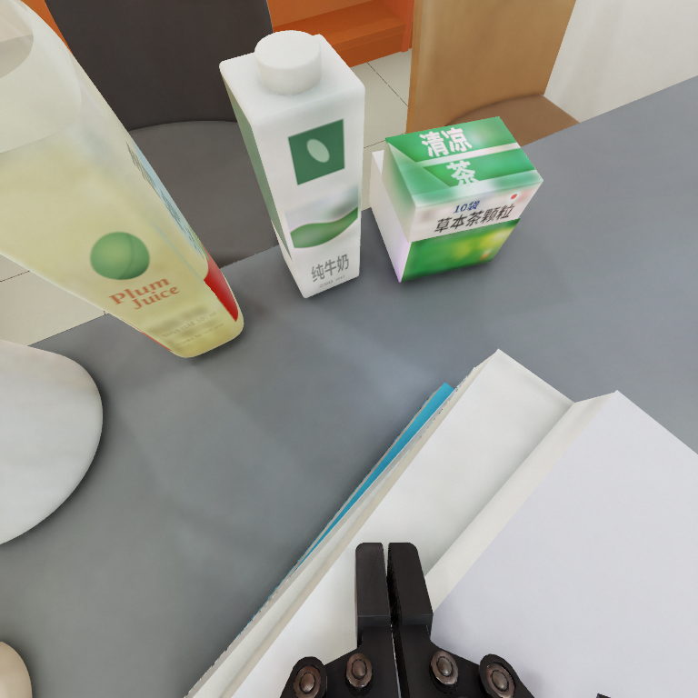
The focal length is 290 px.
> How far away from the viewer does the book @ (214,677) sit?
11.2 centimeters
> What is the distance between the camera and the herbal tea box @ (480,176)?
17.6 centimeters
> Where along the depth axis is the surface at (93,553), counting from the camera?
17.5 centimeters
> camera to the surface at (66,413) distance pls
17.7 centimeters
> is the surface at (216,256) behind the surface at (294,334) depth-wise
yes
> What's the as-the-crow-flies distance from the surface at (239,478) to the herbal tea box @ (480,176)?
24.1 centimeters
> the surface at (239,478) vs the surface at (440,62), which is further away
the surface at (440,62)
> how far away is the surface at (18,621) from the camera in this shot
16.4 centimeters
